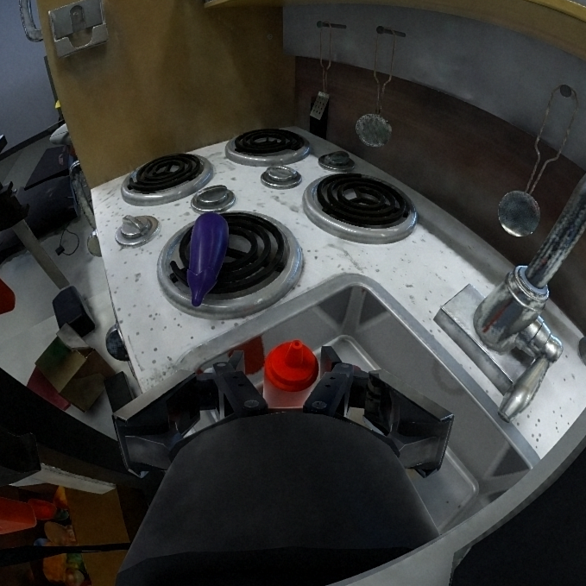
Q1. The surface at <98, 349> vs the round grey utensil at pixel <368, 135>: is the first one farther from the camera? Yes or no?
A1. Yes.

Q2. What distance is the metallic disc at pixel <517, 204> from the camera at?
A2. 21.1 cm.

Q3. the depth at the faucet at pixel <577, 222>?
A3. 11.4 cm.

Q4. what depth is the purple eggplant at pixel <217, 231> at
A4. 22.8 cm.

